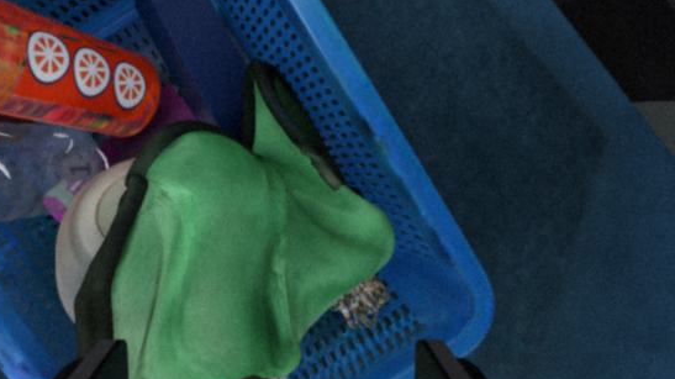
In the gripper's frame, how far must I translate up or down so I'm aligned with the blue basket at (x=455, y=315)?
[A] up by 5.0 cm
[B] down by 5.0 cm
[B] down by 5.0 cm
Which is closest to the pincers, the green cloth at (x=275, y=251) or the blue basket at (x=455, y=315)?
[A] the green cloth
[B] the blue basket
[A] the green cloth
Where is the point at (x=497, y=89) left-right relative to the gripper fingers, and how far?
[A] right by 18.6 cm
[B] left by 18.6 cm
[A] right by 18.6 cm
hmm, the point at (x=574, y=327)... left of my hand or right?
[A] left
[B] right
[B] right
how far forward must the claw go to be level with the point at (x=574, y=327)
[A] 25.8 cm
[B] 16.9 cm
[A] 25.8 cm
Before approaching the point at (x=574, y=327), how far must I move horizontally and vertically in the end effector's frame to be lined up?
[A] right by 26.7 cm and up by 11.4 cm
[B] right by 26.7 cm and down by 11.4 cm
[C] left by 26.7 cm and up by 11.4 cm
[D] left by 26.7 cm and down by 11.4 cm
[B] right by 26.7 cm and down by 11.4 cm
